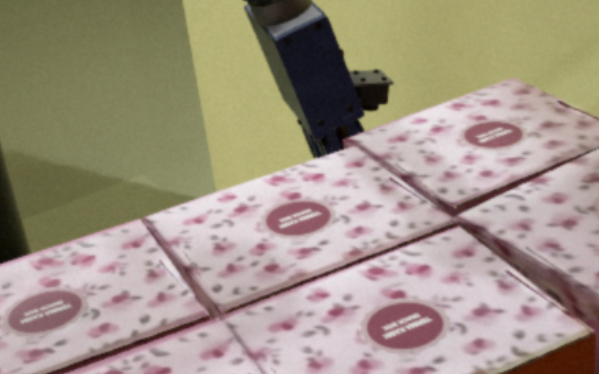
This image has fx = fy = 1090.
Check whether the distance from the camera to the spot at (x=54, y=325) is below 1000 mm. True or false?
true
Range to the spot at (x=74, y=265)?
Depth: 597 mm.
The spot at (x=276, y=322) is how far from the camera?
Estimated at 529 mm.
